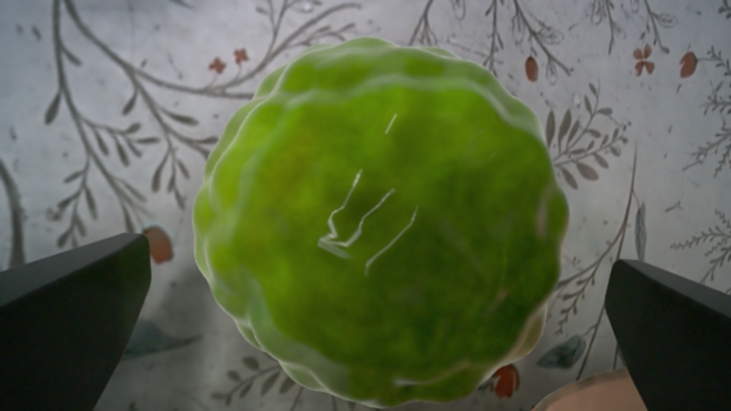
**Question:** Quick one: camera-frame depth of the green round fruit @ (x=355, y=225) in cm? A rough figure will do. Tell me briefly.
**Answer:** Estimated at 9 centimeters.

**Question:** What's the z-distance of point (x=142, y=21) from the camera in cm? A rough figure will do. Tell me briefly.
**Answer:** 14 centimeters, roughly.

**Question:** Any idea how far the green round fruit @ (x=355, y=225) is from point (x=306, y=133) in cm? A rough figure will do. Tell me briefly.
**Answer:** Estimated: 2 centimeters.

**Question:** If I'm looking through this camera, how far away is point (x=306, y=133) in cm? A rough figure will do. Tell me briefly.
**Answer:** Depth: 10 centimeters.

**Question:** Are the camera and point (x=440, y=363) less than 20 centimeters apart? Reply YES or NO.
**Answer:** YES

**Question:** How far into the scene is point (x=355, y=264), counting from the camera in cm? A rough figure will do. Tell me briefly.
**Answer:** Maybe 9 centimeters.

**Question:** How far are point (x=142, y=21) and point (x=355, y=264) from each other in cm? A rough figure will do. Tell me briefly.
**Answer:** Around 9 centimeters, point to point.

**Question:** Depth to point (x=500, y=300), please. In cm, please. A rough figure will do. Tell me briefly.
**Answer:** Close to 10 centimeters.

